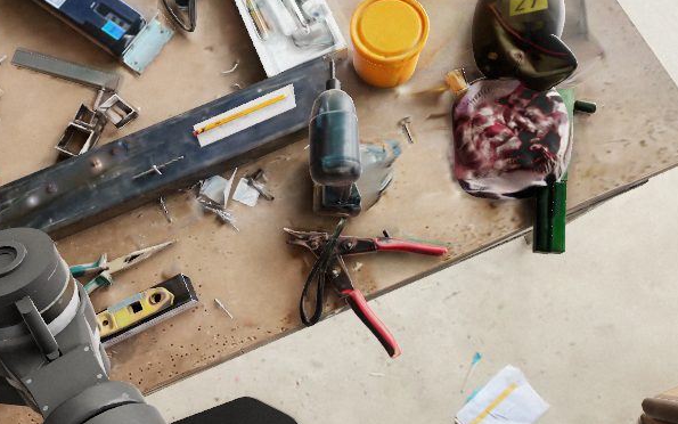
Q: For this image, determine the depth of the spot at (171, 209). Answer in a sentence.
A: The camera is separated from the spot at (171, 209) by 92.0 cm.
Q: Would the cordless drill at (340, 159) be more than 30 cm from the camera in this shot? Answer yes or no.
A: Yes.
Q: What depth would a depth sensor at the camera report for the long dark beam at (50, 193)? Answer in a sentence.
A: The long dark beam at (50, 193) appears at a camera distance of 88.6 cm.
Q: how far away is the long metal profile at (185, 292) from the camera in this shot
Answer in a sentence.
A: Relative to the camera, the long metal profile at (185, 292) sits at a depth of 84.1 cm.
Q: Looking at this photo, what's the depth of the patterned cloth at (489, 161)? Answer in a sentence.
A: From where the picture was taken, the patterned cloth at (489, 161) is about 89.4 cm away.
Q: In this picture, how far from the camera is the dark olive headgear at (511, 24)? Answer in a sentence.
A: The distance from the camera to the dark olive headgear at (511, 24) comes out to 90.6 cm.
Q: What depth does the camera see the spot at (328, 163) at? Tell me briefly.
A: The depth at the spot at (328, 163) is 66.6 cm.
